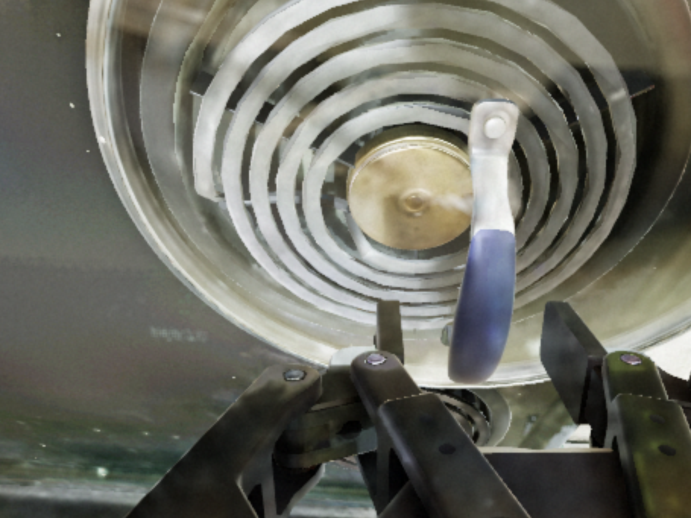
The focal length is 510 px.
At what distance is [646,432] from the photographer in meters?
0.08

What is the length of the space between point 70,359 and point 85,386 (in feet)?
0.12

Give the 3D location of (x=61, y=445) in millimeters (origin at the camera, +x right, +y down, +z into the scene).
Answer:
(-247, 164, 468)

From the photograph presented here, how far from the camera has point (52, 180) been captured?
257 mm

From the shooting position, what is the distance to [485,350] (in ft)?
0.54

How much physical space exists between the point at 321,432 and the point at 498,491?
5.0 cm

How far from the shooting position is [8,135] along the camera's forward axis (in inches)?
9.51

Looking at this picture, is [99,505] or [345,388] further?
[99,505]

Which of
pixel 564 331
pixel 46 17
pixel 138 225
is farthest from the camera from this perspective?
pixel 138 225

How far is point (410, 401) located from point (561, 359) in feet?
0.23

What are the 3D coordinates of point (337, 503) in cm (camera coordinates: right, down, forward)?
(-0.7, 24.8, 51.1)

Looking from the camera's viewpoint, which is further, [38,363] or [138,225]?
[38,363]

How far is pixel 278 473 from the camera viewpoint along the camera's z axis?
0.12m

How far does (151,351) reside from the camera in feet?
1.16

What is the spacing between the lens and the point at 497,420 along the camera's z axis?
38.5cm

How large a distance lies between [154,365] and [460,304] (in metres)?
0.27

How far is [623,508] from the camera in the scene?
0.249ft

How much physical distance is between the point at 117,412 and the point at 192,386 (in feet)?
0.26

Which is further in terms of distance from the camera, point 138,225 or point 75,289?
point 75,289

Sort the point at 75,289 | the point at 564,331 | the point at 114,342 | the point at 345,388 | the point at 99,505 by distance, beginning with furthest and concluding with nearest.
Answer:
the point at 99,505
the point at 114,342
the point at 75,289
the point at 564,331
the point at 345,388

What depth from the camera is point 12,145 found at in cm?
24.5

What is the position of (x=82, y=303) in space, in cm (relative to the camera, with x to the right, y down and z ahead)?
(-15.6, 2.7, 32.2)

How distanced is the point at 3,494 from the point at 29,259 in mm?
337
